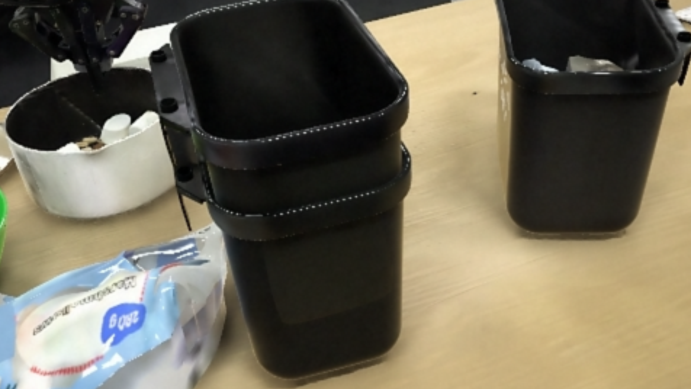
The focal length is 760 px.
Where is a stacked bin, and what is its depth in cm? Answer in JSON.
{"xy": [334, 92], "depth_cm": 58.8}
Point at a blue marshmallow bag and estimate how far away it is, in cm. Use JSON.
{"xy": [145, 306], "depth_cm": 48.9}
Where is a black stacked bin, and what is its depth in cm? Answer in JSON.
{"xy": [272, 343], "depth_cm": 49.4}
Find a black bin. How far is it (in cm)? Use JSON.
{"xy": [579, 148], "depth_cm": 57.1}
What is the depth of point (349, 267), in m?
0.467
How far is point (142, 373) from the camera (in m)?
0.491
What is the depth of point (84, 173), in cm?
67.3
